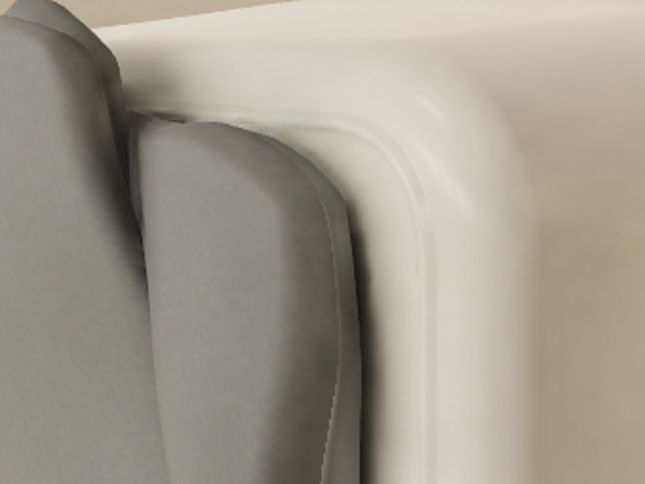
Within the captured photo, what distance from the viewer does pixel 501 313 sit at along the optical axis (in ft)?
0.548

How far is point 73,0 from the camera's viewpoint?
462 millimetres

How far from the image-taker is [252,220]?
177mm

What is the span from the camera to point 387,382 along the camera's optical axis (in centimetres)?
18.3

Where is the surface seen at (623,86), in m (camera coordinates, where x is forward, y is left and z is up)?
(0.187, -0.050, 0.026)

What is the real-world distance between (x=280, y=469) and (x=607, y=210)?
0.066m

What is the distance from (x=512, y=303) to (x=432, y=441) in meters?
0.026

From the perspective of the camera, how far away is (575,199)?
17.2cm

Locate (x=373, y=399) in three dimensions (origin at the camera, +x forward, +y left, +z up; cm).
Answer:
(18.6, -0.9, -2.6)

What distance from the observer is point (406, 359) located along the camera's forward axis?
179 mm

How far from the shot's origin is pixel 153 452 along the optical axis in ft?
0.702

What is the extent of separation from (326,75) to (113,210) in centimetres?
4.6

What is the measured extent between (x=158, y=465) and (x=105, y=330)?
28mm

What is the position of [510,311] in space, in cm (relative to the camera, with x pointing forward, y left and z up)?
(16.7, -2.8, -1.0)

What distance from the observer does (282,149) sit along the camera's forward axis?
0.609 feet

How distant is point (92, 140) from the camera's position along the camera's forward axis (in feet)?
0.655

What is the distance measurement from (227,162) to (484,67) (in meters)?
0.044
